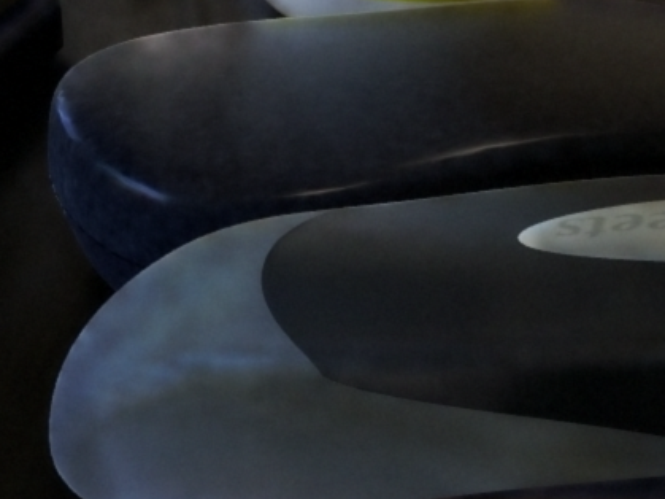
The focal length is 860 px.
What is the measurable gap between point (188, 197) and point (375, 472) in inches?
2.53

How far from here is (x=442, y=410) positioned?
0.101 m

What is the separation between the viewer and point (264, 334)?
0.342 feet

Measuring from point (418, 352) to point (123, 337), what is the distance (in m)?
0.042

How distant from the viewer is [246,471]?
0.118 m

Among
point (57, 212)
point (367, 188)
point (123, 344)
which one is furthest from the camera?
point (57, 212)

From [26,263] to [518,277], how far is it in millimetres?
139

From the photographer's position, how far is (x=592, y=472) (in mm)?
103

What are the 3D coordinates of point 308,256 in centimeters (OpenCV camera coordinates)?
(-0.3, 0.1, 11.1)

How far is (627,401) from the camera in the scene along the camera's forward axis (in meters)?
0.093

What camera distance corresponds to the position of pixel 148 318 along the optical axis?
0.376 ft

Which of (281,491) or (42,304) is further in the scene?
(42,304)

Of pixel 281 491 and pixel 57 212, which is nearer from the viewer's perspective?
pixel 281 491

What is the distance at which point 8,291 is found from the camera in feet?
0.641

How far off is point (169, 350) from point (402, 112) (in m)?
0.079

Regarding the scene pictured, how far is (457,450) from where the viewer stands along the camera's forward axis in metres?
0.105

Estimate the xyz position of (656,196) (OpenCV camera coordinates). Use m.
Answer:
(0.039, -0.006, 0.102)

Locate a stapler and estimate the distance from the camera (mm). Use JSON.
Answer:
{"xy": [491, 425], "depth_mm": 101}
